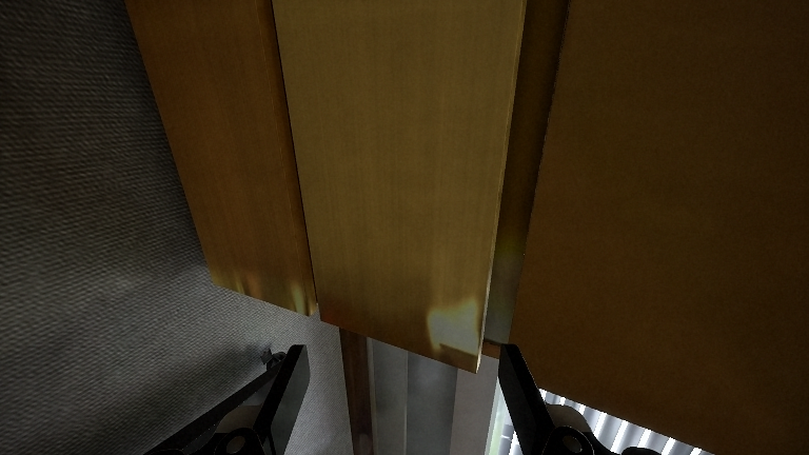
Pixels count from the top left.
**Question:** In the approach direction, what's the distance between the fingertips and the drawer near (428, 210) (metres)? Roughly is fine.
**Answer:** 0.13 metres from the fingertips.

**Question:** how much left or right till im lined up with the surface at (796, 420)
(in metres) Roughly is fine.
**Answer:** About 0.25 metres to the right, I think.

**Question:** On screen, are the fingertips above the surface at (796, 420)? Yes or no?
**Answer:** Yes.

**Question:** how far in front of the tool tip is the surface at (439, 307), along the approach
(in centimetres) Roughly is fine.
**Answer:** It's 12 centimetres.

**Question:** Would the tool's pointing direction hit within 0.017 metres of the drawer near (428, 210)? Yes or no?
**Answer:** no

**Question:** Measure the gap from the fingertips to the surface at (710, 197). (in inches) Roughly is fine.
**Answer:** My estimate: 8 inches.

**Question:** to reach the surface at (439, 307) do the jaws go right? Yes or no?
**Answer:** yes

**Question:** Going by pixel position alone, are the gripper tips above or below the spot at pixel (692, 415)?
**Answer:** In the frame, the gripper tips are above the spot at pixel (692, 415).

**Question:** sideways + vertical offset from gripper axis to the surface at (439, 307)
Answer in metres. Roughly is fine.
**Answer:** It's 0.03 metres to the right and 0.08 metres down.

